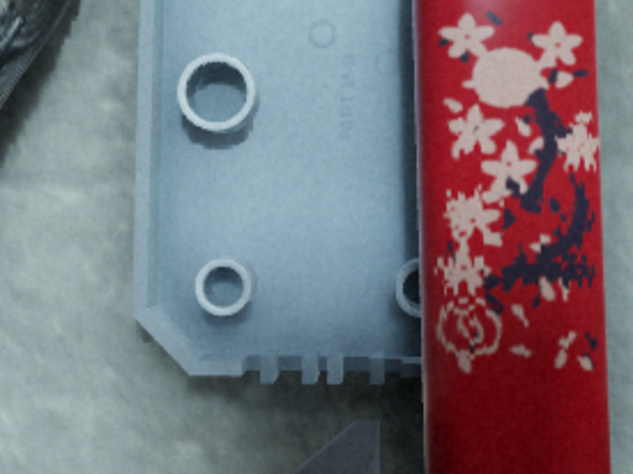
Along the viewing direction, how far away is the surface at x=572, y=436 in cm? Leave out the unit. 11
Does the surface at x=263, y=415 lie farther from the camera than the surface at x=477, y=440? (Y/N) Y.
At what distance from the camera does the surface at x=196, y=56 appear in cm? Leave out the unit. 13
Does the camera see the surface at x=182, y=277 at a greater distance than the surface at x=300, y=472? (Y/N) Y.
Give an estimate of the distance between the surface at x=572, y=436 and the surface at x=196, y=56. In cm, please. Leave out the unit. 6
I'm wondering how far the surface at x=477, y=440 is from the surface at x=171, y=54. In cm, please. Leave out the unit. 6
